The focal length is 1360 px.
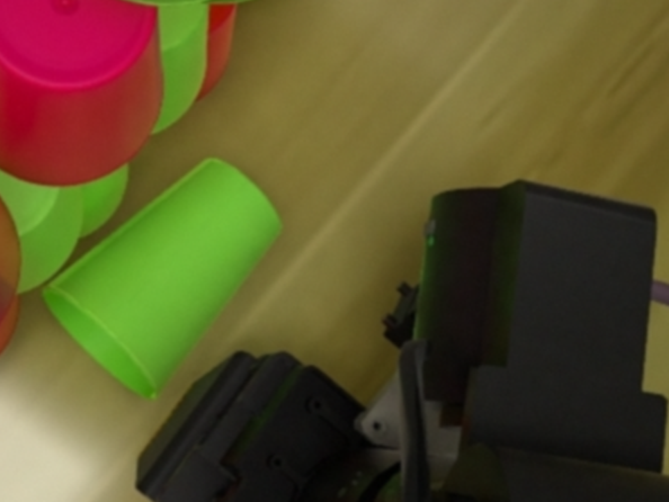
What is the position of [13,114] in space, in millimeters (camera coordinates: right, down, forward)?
(-78, -33, 326)

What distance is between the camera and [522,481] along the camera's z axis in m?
0.28

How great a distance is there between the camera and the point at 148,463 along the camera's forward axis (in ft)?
1.55

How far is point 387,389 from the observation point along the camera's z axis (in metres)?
0.45

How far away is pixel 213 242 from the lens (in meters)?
0.51

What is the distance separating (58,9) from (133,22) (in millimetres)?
17

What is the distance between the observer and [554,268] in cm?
34.4

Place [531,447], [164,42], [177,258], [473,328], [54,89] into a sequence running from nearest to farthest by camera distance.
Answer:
[54,89] < [531,447] < [473,328] < [164,42] < [177,258]

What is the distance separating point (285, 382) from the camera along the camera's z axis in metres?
0.45

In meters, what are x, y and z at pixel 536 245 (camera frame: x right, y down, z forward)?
(0.050, -0.001, 0.344)

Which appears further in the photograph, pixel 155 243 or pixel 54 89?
pixel 155 243

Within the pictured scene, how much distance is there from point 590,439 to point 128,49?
14.6 centimetres

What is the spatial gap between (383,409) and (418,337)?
0.255 ft

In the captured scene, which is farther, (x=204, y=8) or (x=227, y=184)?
(x=227, y=184)

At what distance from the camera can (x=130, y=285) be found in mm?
497

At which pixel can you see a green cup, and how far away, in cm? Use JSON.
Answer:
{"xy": [205, 251], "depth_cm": 51.1}

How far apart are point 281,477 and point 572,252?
0.14 metres

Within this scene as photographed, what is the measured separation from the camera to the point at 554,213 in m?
0.35
